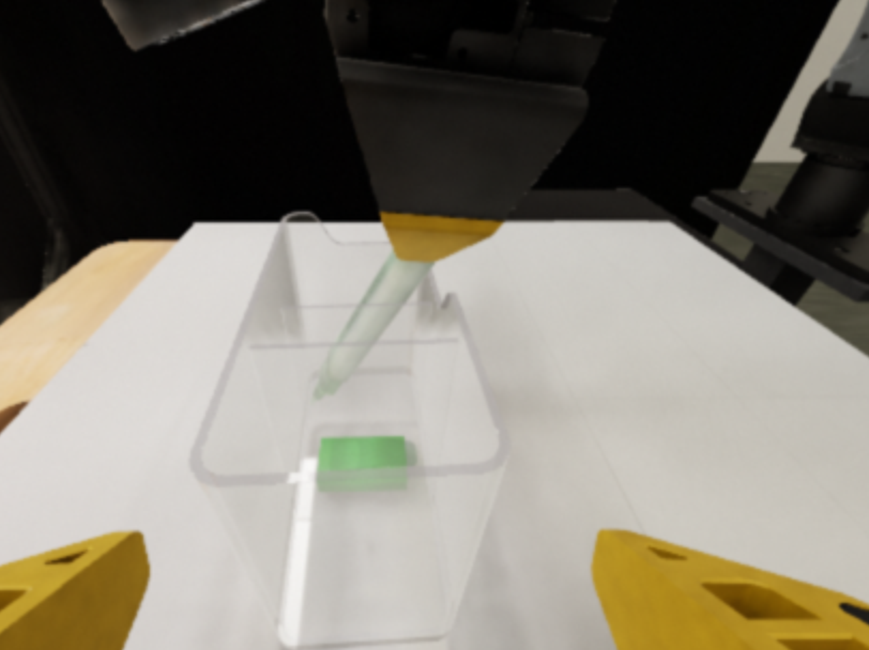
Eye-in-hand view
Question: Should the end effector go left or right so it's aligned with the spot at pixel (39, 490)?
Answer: Left

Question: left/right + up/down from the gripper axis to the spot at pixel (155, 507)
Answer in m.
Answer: Left by 0.095 m; down by 0.055 m

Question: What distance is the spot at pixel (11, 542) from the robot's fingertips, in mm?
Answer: Approx. 168 mm

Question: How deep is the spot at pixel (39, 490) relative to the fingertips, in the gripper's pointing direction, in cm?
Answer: Approx. 7.9 cm

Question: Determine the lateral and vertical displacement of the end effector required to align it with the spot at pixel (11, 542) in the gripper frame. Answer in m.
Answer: Left by 0.146 m; down by 0.060 m

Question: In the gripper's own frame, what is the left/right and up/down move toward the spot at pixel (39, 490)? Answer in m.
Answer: Left by 0.150 m; down by 0.052 m

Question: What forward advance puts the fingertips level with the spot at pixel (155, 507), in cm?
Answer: Approx. 7.1 cm

